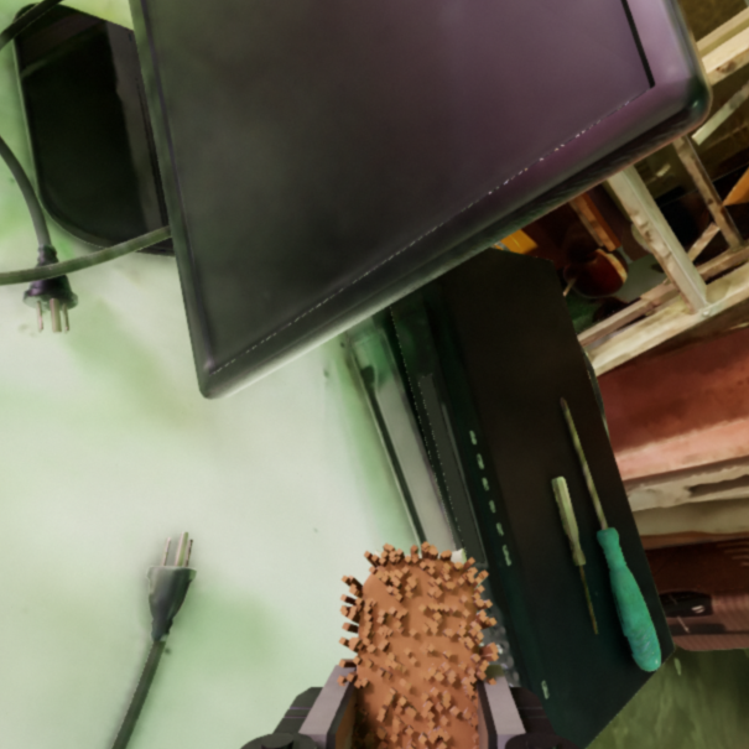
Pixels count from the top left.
Tell me the horizontal and vertical moves to align the end effector with the small pale handled screwdriver near (565, 509). Reply in plain English.
Shift 11.7 cm right and 2.4 cm up.
The black cord near (10, 159), left of the hand or right of it? Reply in plain English.
That's left.
Compute the distance from the fingertips to the teal handled screwdriver near (648, 654). Reply in plain English.
About 42.4 cm from the teal handled screwdriver near (648, 654).
Robot, is the black power cord near (168, 604) under 16 cm from your finger tips? (yes/no)
no
What is the vertical displacement of the black cord near (10, 159) from the gripper axis in the tool frame? Reply in plain English.
Jog 24.1 cm up.
How much further along its pointing direction must the tool tip go to reach the level of the small pale handled screwdriver near (565, 509)? Reply in plain English.
Still 34.3 cm.
